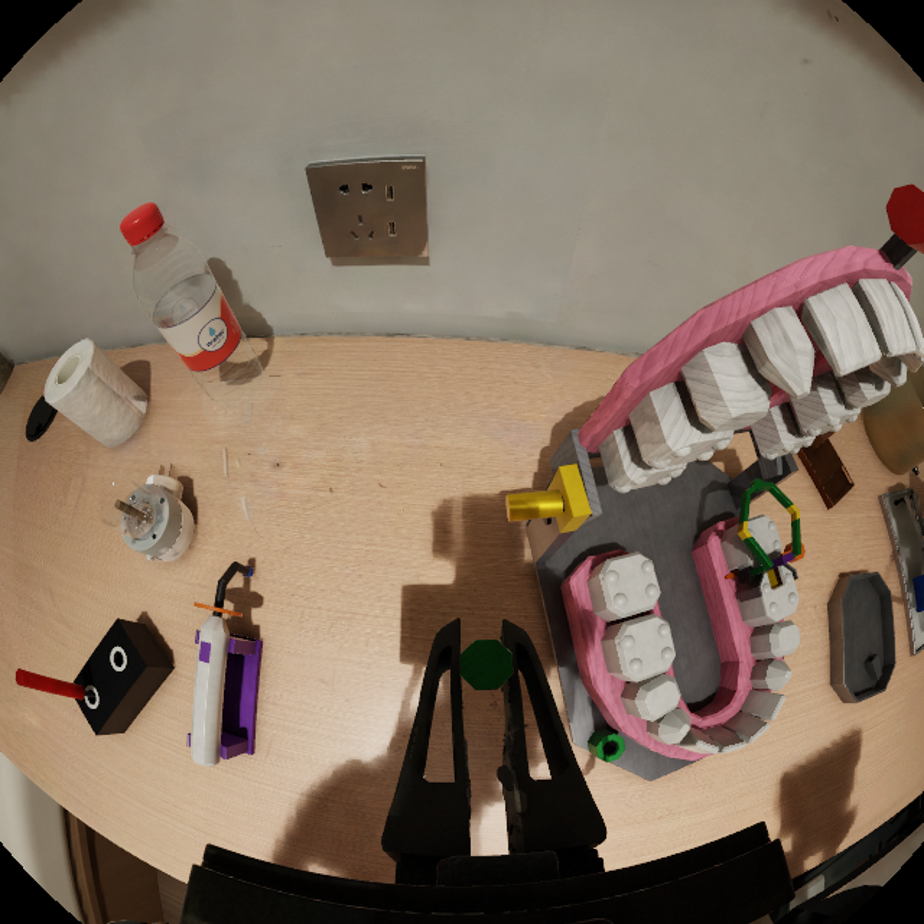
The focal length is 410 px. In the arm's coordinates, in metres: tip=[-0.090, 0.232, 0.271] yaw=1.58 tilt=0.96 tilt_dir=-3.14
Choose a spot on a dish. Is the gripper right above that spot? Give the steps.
Dish: at (853, 621)
Spot straight below the gripper: (466, 641)
Error right in the picture ≈ 0.389 m
Error up in the picture ≈ -0.036 m, after correcting for the viewing angle (in raw pixels, the point is above the landing spot)
Picture right, in the arm's axes = (cos(yaw), sin(yaw)) = (cos(1.58), sin(1.58)) = (-0.009, 1.000)
Picture up, in the arm's axes = (-sin(yaw), cos(yaw)) = (-1.000, -0.009)
Move = error right * picture right + error up * picture up = 0.389 * (-0.009, 1.000) + (-0.036) * (-1.000, -0.009) = (0.032, 0.389) m
New position = tip + move = (-0.090, 0.232) + (0.032, 0.389) = (-0.058, 0.621) m
Length of the move = sqrt(0.032^2 + 0.389^2) = 0.390 m
Lined up (within 0.02 m)? 0.390 >= 0.02, so no
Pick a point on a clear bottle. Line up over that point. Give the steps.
Clear bottle: at (199, 334)
Spot straight below the gripper: (466, 641)
Error right in the picture ≈ -0.209 m
Error up in the picture ≈ 0.198 m
Picture right, in the arm's axes = (cos(yaw), sin(yaw)) = (cos(1.58), sin(1.58)) = (-0.009, 1.000)
Picture up, in the arm's axes = (-sin(yaw), cos(yaw)) = (-1.000, -0.009)
Move = error right * picture right + error up * picture up = -0.209 * (-0.009, 1.000) + 0.198 * (-1.000, -0.009) = (-0.196, -0.211) m
New position = tip + move = (-0.090, 0.232) + (-0.196, -0.211) = (-0.286, 0.021) m
Length of the move = sqrt((-0.196)^2 + (-0.211)^2) = 0.288 m
Lined up already (within 0.02 m)? 0.288 >= 0.02, so no
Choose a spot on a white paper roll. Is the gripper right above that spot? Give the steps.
White paper roll: at (119, 404)
Spot straight below the gripper: (466, 641)
Error right in the picture ≈ -0.351 m
Error up in the picture ≈ 0.181 m
Picture right, in the arm's axes = (cos(yaw), sin(yaw)) = (cos(1.58), sin(1.58)) = (-0.009, 1.000)
Picture up, in the arm's axes = (-sin(yaw), cos(yaw)) = (-1.000, -0.009)
Move = error right * picture right + error up * picture up = -0.351 * (-0.009, 1.000) + 0.181 * (-1.000, -0.009) = (-0.178, -0.353) m
New position = tip + move = (-0.090, 0.232) + (-0.178, -0.353) = (-0.268, -0.121) m
Length of the move = sqrt((-0.178)^2 + (-0.353)^2) = 0.395 m
Lined up (within 0.02 m)? 0.395 >= 0.02, so no
